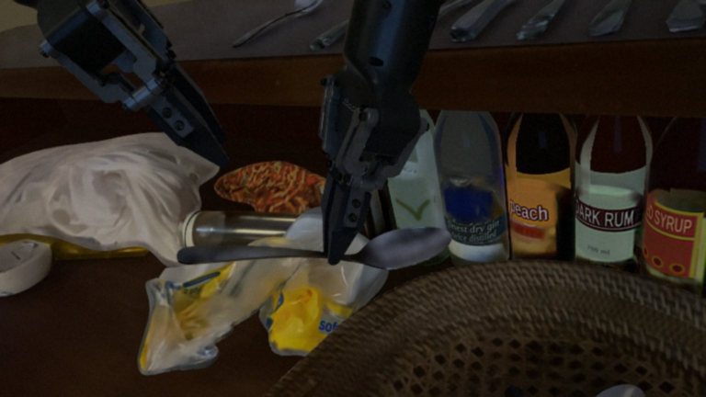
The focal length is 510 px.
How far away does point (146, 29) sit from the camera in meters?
0.316

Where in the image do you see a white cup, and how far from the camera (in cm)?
(34, 255), 84.6 cm

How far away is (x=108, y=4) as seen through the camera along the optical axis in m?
0.248

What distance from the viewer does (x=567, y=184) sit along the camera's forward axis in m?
0.548

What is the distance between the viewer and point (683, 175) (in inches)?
17.89

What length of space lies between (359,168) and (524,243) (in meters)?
0.367

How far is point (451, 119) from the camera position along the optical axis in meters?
0.564

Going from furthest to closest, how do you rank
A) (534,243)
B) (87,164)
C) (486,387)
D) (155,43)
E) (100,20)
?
(87,164), (534,243), (486,387), (155,43), (100,20)

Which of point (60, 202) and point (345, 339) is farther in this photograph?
point (60, 202)

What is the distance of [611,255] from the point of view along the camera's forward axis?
54.4 centimetres

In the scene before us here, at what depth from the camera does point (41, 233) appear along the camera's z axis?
900mm

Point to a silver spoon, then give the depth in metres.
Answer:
(404, 248), 0.382 metres

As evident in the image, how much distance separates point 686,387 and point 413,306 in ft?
0.864

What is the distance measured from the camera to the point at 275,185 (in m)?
0.818

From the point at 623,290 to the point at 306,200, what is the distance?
442 millimetres

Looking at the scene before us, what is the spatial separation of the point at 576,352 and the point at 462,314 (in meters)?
0.120

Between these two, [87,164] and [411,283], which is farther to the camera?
[87,164]

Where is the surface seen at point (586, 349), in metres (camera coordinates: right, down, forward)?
(0.239, 0.155, 0.523)

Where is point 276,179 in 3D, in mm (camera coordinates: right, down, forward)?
(-123, -30, 821)
